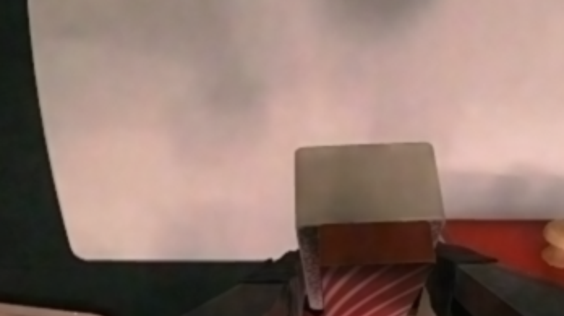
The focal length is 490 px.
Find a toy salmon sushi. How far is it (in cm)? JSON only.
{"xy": [367, 256], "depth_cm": 10.1}
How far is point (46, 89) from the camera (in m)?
0.206
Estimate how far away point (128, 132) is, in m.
0.227
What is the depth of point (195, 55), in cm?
21.0
